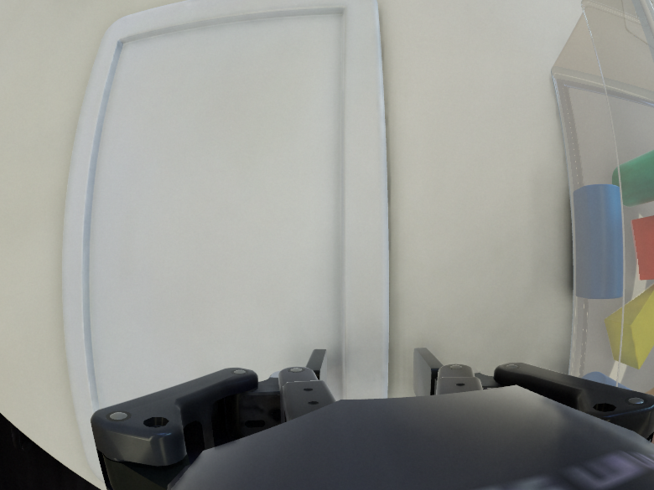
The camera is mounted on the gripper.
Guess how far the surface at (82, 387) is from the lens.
18.0 centimeters
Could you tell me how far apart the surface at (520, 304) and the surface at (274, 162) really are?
15.5 centimeters
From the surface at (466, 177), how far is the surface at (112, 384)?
24.5 centimeters
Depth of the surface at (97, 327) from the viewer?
18.7 centimeters
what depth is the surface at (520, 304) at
17.5 centimeters
